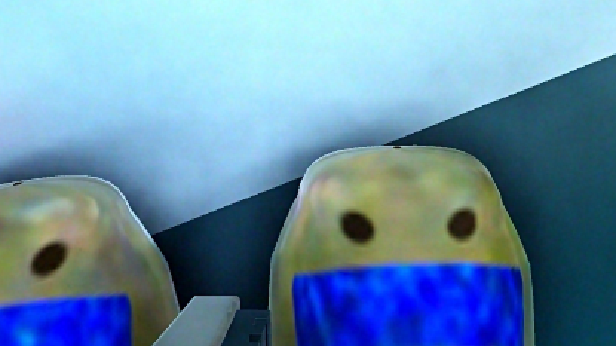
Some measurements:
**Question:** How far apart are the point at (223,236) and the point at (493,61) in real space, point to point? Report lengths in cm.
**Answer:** 3.7 cm

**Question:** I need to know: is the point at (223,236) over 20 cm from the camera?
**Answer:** nope

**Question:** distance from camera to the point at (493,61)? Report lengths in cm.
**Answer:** 12.1 cm

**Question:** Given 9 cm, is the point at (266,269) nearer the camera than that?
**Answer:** nope

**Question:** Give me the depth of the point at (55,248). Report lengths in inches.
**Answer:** 4.3 in

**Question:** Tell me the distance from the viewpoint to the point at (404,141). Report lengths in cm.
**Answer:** 12.3 cm

